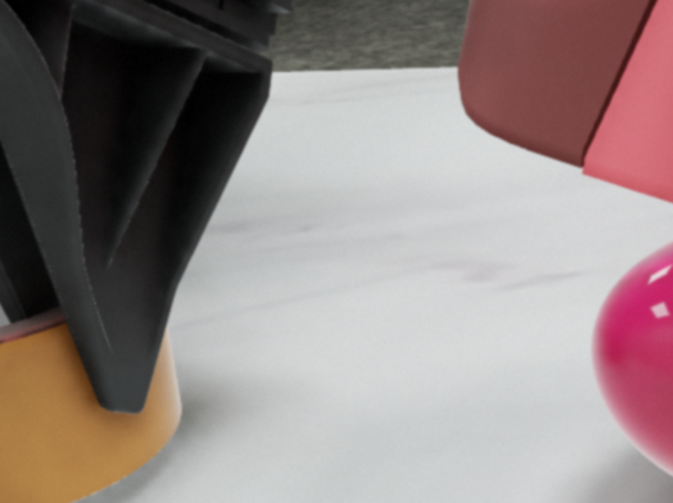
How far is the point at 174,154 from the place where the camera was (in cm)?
37.4

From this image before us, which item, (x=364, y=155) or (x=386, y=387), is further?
(x=364, y=155)

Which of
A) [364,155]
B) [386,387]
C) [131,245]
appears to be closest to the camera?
[131,245]

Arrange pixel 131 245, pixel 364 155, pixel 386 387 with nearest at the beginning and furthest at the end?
pixel 131 245 < pixel 386 387 < pixel 364 155

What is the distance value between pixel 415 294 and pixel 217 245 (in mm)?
82

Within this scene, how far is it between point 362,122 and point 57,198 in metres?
0.308

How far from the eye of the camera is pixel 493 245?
0.501 m

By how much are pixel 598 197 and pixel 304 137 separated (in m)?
0.136

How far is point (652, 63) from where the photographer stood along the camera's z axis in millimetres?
188

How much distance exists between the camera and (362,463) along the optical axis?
386mm

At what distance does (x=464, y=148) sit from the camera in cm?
59.0

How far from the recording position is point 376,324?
18.05 inches

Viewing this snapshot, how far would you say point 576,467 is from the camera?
37.1cm

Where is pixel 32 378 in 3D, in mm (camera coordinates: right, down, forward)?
(-62, 26, 358)

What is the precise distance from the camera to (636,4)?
190 mm

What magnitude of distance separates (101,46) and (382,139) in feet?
0.887

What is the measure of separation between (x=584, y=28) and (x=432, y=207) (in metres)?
0.348

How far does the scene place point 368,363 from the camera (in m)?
0.436

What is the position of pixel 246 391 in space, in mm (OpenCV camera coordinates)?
(-22, 35, 430)

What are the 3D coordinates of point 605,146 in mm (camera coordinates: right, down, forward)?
(29, -11, 185)

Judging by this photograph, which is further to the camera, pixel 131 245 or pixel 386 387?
pixel 386 387
